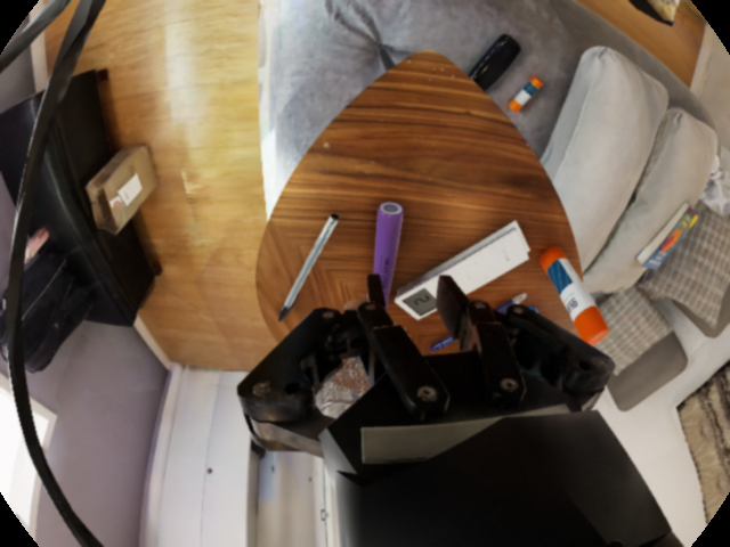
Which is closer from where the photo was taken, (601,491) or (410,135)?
(601,491)

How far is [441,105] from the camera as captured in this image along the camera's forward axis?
0.164 m

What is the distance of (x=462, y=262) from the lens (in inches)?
9.54

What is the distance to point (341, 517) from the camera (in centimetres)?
4.7

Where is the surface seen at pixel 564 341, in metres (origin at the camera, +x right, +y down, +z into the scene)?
(0.080, 0.027, 0.098)

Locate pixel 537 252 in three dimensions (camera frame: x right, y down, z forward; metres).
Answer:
(0.174, -0.021, 0.260)

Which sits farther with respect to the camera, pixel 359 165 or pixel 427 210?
pixel 427 210

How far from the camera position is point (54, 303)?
76.3 cm

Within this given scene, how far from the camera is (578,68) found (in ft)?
1.369

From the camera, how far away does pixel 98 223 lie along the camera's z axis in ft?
2.750

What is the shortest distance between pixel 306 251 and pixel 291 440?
18.7cm

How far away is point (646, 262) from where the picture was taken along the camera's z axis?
572 millimetres

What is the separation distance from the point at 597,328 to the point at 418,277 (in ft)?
0.567

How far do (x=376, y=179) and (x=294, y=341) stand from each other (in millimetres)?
141

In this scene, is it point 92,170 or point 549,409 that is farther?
point 92,170

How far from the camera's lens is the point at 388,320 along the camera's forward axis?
11.5 centimetres

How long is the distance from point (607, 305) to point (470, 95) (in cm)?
149.6
